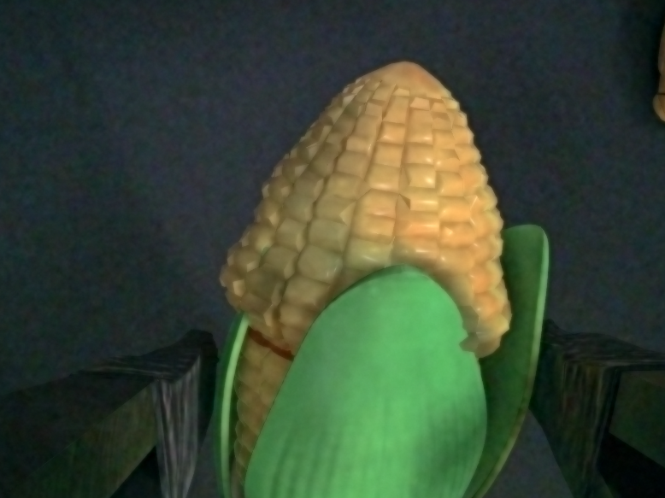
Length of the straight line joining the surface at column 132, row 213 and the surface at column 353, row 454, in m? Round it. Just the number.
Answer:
0.16
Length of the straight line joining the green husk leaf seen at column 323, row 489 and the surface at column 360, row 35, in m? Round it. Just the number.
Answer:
0.15
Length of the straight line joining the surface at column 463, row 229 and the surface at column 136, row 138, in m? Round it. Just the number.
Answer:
0.15
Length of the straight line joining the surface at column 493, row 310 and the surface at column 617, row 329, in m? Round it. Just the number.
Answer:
0.16
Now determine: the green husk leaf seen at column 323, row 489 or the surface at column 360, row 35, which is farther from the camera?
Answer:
surface at column 360, row 35
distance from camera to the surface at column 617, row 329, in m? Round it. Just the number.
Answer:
0.25
